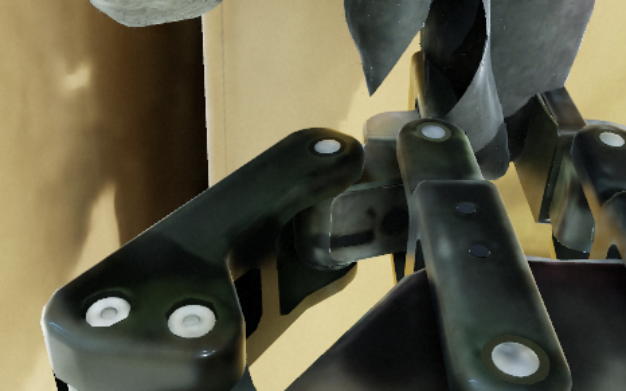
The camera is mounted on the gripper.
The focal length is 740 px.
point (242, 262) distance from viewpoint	4 inches.
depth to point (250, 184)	4 inches.
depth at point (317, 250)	5 inches.
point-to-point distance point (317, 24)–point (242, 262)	6 inches.
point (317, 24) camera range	9 inches.
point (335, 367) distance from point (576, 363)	1 inch.
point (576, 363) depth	3 inches.
